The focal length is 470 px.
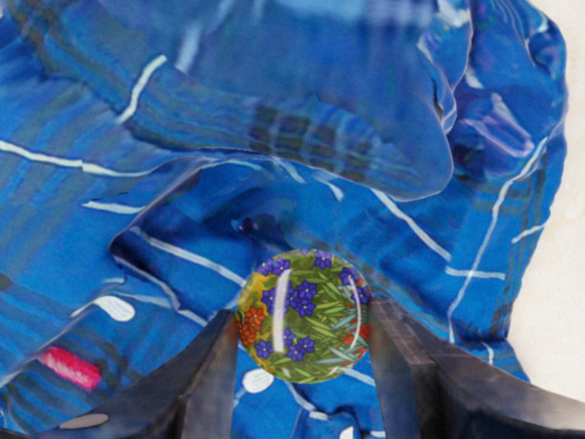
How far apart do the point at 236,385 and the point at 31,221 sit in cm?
12.4

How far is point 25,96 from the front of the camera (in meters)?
0.173

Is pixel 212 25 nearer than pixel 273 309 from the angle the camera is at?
No

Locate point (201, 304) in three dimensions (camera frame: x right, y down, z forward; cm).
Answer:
(-4.5, 4.2, 23.4)

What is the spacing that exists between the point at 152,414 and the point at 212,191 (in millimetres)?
179

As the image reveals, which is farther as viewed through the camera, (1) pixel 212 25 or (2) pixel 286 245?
(2) pixel 286 245

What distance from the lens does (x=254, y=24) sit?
0.590 ft

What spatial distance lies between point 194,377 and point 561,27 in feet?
0.892

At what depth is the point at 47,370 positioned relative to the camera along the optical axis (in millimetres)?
223

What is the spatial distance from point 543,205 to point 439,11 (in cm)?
12.4

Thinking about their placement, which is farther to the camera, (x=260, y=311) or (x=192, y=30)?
(x=192, y=30)

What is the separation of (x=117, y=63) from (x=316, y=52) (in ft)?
0.236

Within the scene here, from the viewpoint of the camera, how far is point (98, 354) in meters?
0.230

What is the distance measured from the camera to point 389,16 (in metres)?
0.192

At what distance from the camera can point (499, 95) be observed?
22.5cm

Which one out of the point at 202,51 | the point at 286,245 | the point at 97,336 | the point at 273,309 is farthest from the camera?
the point at 286,245

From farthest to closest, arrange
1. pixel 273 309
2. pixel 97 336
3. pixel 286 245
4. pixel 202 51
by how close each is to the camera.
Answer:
pixel 286 245, pixel 97 336, pixel 202 51, pixel 273 309

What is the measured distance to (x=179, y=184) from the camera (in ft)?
0.730

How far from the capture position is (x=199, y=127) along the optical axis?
17.5 centimetres

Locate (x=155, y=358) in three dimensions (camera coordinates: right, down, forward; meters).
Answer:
(-0.065, 0.066, 0.224)

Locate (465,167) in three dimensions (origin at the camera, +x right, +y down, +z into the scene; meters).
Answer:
(0.088, -0.026, 0.239)

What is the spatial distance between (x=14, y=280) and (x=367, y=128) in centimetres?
15.9

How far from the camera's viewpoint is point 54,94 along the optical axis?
0.569ft
